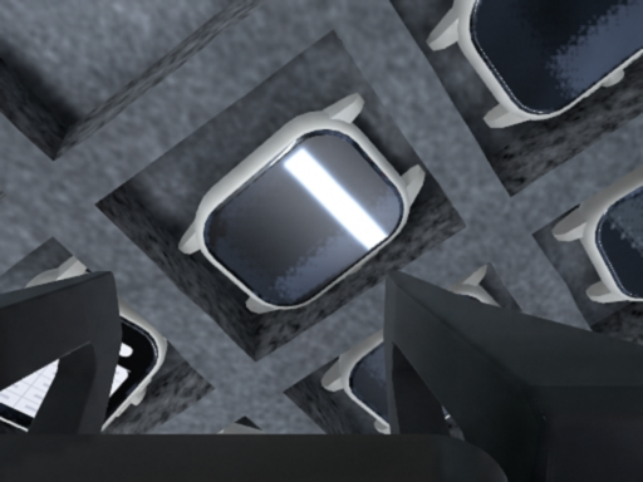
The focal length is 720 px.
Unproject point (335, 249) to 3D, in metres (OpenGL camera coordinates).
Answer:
(0.003, -0.002, -0.174)

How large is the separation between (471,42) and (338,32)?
0.103 feet

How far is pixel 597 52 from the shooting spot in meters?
0.159

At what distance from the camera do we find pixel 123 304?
176 millimetres

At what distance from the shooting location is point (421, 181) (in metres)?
0.174

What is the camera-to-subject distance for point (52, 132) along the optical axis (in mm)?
154

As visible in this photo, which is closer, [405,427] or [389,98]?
[405,427]

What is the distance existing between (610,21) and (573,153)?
2.9cm

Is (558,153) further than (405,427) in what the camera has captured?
Yes

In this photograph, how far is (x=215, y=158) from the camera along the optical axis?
0.172 metres

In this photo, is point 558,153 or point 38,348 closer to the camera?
point 38,348

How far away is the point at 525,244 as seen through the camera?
0.172 meters

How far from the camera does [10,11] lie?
150 millimetres

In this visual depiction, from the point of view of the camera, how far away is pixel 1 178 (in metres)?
0.146

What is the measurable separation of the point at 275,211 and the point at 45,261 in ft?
0.197

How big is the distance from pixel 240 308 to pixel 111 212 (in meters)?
0.049

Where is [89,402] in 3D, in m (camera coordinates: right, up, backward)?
(-0.036, -0.025, -0.112)
